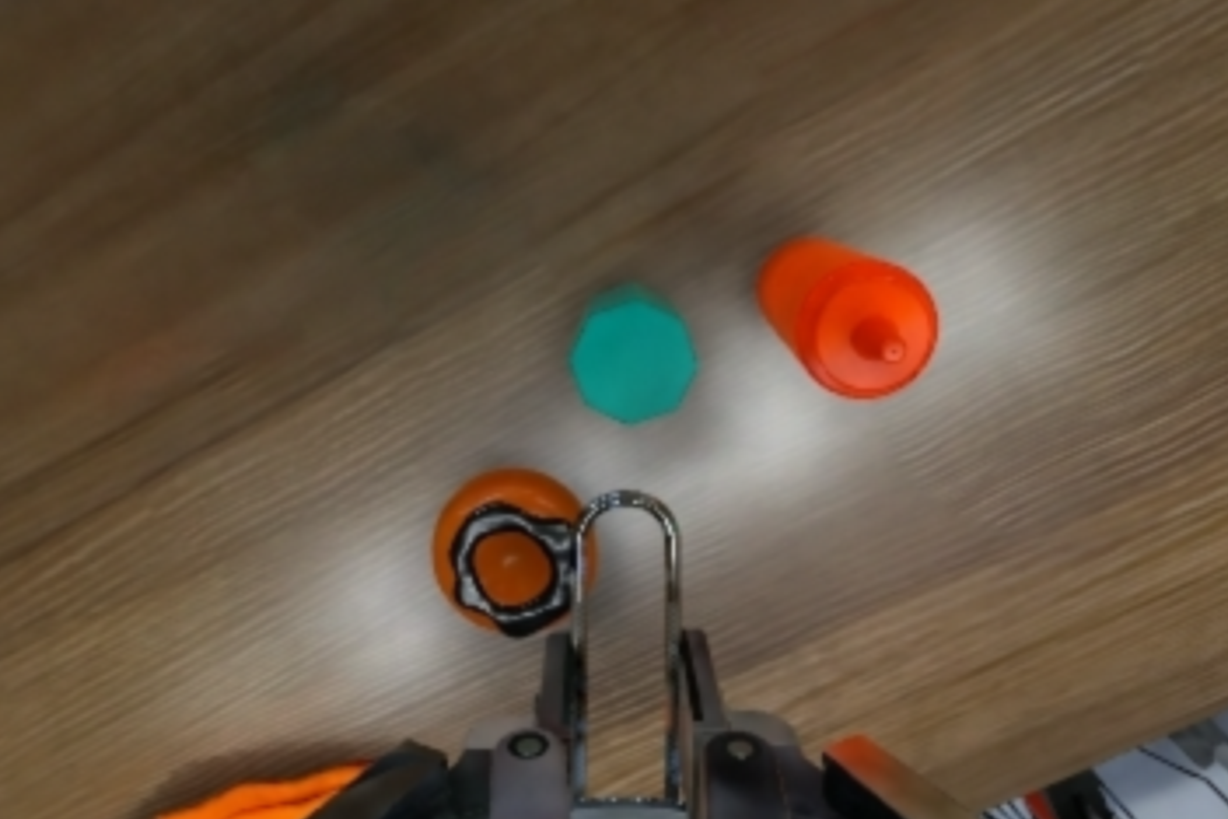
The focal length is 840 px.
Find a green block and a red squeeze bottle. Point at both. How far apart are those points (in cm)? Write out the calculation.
Green block: pixel (634, 362), depth ≈ 25.8 cm
Red squeeze bottle: pixel (886, 341), depth ≈ 18.4 cm
Gap across the image ≈ 5.2 cm
Depth gap = 25.8 − 18.4 = 7.4 cm
Distance = √(gap across the image² + depth gap²) = √(5.2² + 7.4²) = 9.0 cm
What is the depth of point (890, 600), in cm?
32.3
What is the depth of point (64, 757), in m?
0.344
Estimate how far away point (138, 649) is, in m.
0.331
